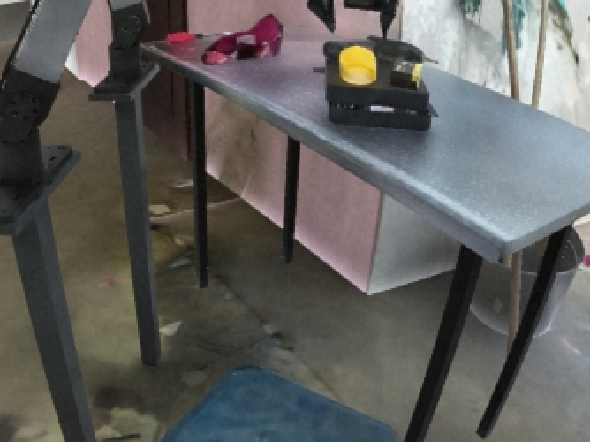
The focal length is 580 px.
Input: checking depth order, point (78, 412) or the maroon pouch near (260, 45) nearer the camera?
Output: point (78, 412)
Input: Could you figure out which of the black tool case near (340, 89) and point (310, 425) is farther away?
Output: the black tool case near (340, 89)
Input: Compute the norm of the vector from the black tool case near (340, 89) to the maroon pouch near (260, 45). Say it as you would aloud.
Output: four hundred twenty-five millimetres
Input: what is distance between point (140, 188) and point (133, 110)
Say it as you would aloud.
Output: one hundred seventy millimetres
Input: Pick the nearer of point (133, 110) and point (292, 197).
Output: point (133, 110)
Input: Estimate the real-world distance between point (292, 197) and point (131, 179). Say it as you would aloud.
Output: seven hundred seventeen millimetres
Input: Let me know whether point (140, 188) is farther from the camera than 870 millimetres. Write 1 for yes and 0 for no.
Output: 1
